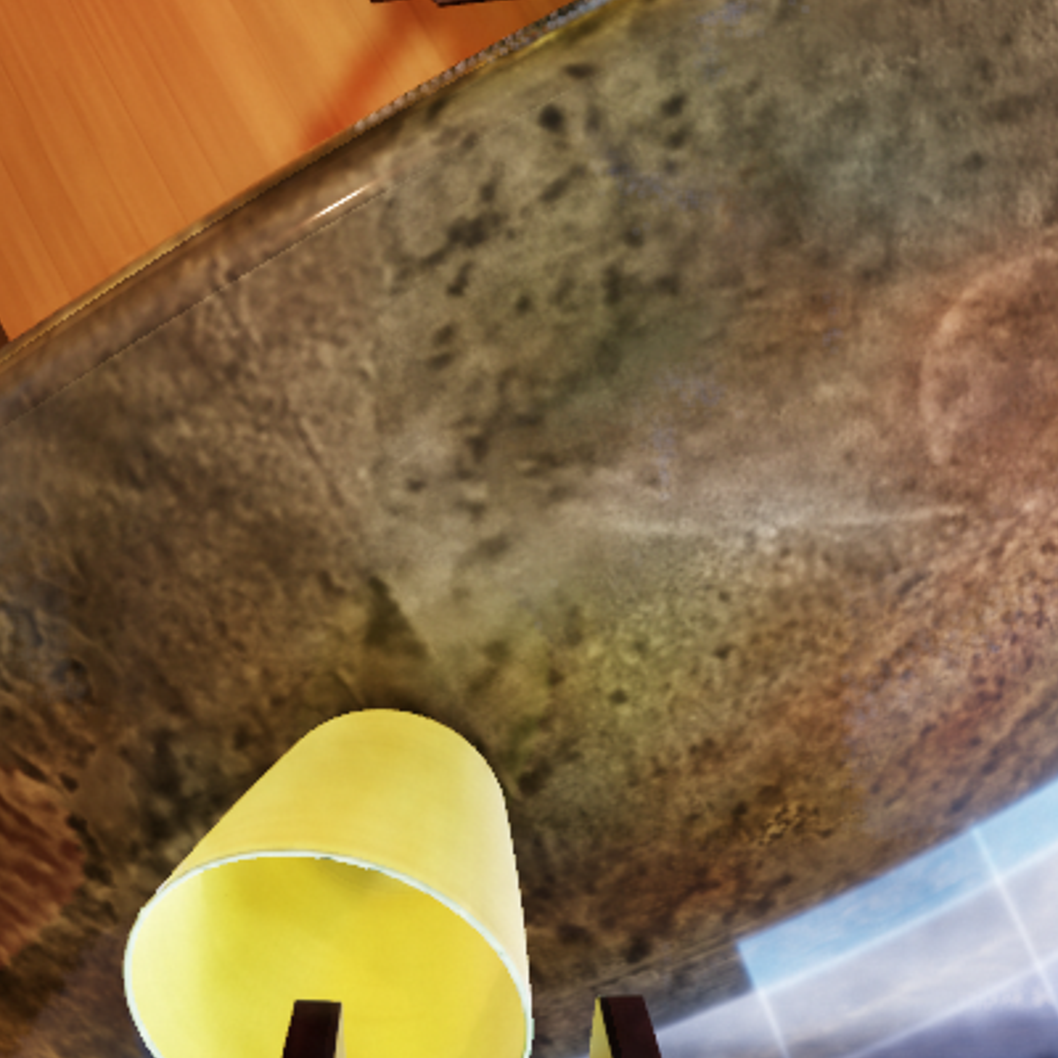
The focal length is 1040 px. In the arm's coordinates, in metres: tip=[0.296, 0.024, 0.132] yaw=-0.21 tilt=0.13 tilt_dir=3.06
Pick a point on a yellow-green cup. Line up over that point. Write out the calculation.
Yellow-green cup: pixel (387, 815)
Where the gripper would land: (495, 834)
Error right in the image: about -0.019 m
Error up in the image: about 0.016 m
Image right, in the arm's axes = (cos(yaw), sin(yaw)) = (cos(-0.21), sin(-0.21)) = (0.978, -0.208)
Image up, in the arm's axes = (-sin(yaw), cos(yaw)) = (0.208, 0.978)
Move = error right * image right + error up * image up = -0.019 * (0.978, -0.208) + 0.016 * (0.208, 0.978) = (-0.015, 0.020) m
Target = tip + move = (0.296, 0.024) + (-0.015, 0.020) = (0.281, 0.044) m
Distance to move = sqrt((-0.015)^2 + 0.020^2) = 0.025 m
Already lined up (within 0.02 m)? 0.025 >= 0.02, so no
